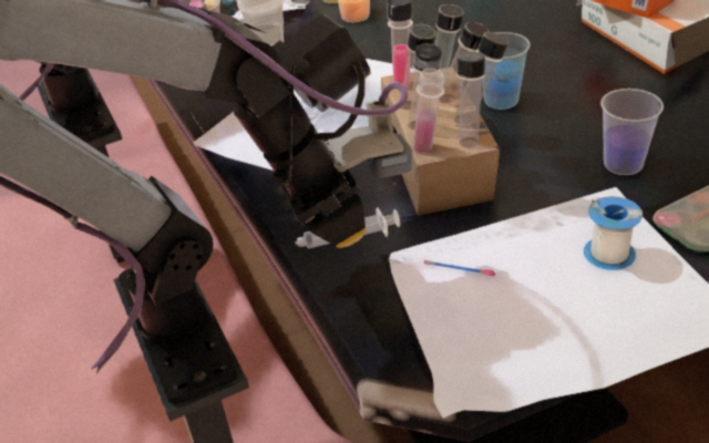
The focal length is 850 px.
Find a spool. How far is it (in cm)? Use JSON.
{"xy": [617, 239], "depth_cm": 88.8}
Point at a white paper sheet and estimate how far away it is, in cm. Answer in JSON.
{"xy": [503, 323], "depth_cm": 86.0}
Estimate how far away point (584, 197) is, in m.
1.00
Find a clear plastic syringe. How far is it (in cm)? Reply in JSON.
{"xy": [379, 222], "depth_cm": 90.9}
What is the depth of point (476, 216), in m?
0.99
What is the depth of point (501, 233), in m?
0.97
